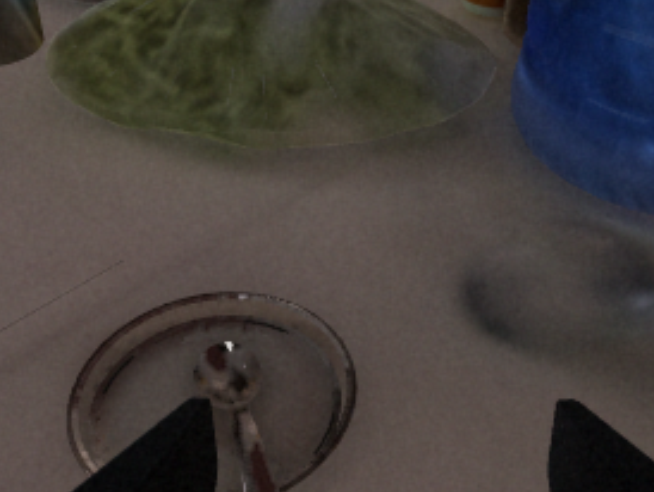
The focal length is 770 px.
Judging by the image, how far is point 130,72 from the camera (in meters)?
0.436

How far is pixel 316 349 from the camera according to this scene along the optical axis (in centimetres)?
30.6

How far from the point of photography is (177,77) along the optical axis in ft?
1.405

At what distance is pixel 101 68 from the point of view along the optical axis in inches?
17.46

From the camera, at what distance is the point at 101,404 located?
28.8 cm

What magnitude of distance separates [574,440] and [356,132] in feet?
1.084

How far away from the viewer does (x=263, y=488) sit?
0.237 meters

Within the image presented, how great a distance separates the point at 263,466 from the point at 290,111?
22.1cm

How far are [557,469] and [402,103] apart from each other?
0.336 m

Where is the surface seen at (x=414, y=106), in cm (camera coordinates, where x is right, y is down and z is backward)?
(4.9, -7.9, -42.7)

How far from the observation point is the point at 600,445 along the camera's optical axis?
0.090m

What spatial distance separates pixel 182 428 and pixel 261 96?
335 millimetres

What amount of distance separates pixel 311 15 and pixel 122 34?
108 millimetres

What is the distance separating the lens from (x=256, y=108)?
1.357 feet

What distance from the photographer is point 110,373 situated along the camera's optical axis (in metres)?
0.298

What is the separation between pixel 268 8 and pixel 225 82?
4.8 centimetres

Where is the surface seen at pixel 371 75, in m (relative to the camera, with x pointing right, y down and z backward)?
(0.025, -0.095, -0.421)

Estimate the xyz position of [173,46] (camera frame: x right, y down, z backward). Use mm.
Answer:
(-85, -111, -434)
